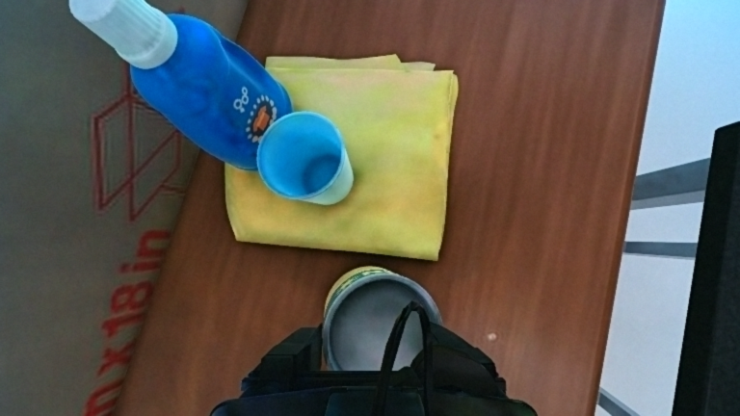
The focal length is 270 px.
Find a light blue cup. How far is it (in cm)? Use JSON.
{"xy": [305, 140], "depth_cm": 17.9}
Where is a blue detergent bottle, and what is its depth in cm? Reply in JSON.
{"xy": [195, 80], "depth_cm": 12.4}
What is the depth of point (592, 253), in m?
0.195
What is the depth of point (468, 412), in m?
0.083
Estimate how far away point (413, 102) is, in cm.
21.0
